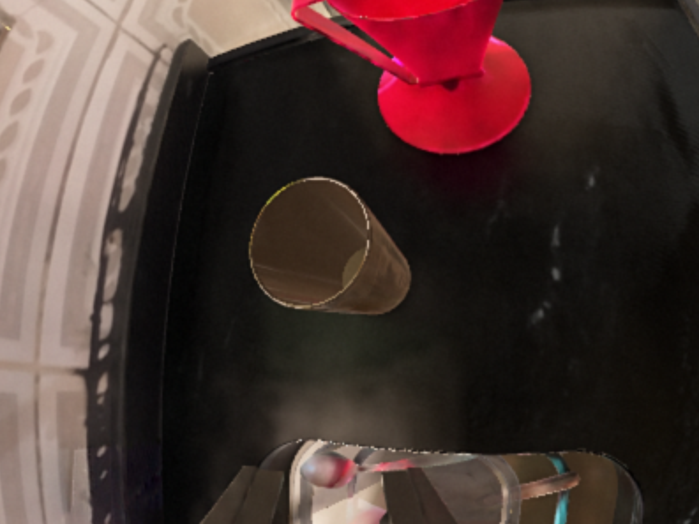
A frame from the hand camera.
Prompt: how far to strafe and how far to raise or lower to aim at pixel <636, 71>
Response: Adjust 0.246 m to the right and 0.227 m up.

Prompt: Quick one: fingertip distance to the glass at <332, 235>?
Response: About 0.175 m.

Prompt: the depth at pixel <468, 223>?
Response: 0.268 m from the camera.

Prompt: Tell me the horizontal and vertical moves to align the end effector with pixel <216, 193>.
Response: About 0.119 m to the left and 0.148 m up.

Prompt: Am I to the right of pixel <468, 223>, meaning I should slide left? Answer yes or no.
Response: No

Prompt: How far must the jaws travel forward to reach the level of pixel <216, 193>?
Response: 0.256 m more.

